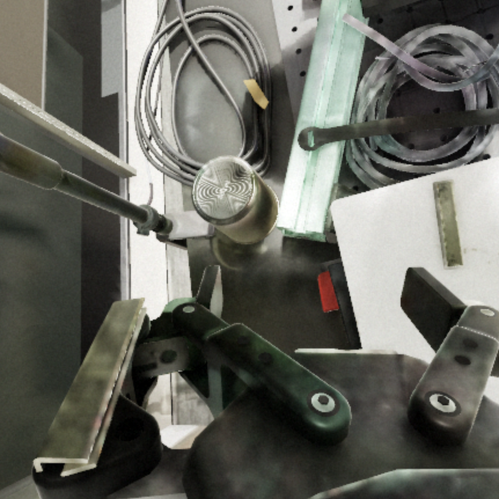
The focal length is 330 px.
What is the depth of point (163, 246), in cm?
140.0
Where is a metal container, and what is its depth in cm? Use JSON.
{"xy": [213, 197], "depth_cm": 27.5}
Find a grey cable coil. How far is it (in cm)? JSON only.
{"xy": [492, 68], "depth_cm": 26.2}
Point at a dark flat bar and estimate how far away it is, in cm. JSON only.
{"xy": [386, 126], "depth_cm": 25.6}
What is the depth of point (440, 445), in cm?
6.9
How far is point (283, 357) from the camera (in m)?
0.08
